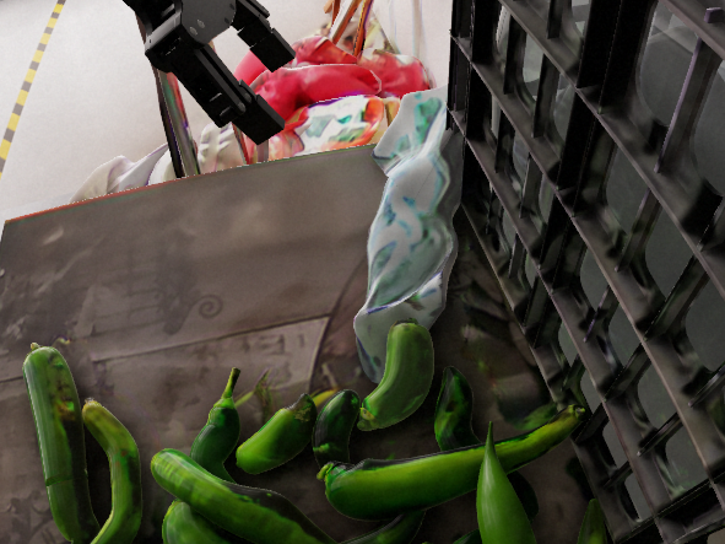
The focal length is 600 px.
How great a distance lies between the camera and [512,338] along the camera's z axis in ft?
1.11

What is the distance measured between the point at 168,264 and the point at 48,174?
143.8 cm

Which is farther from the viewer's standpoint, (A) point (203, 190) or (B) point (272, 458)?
(A) point (203, 190)

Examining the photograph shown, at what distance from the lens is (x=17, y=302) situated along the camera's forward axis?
1.183 ft

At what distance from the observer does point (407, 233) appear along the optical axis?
0.37 metres

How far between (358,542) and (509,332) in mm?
154

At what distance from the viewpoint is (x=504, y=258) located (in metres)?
0.35

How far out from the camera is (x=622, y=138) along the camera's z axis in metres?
0.18

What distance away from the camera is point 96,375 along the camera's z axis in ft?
1.07

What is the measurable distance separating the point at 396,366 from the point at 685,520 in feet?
0.53

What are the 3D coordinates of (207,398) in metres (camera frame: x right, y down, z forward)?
(-0.086, 0.069, 0.318)

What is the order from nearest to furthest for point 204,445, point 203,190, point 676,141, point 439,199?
point 676,141 → point 204,445 → point 439,199 → point 203,190

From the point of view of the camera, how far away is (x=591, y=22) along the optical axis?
0.17m

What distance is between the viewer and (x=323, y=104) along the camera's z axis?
1503 mm

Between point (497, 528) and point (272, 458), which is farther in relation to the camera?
point (272, 458)

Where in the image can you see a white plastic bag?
(407, 252)

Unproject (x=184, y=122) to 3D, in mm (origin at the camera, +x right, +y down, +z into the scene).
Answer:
(-329, -277, 1045)

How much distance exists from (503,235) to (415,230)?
0.06 metres
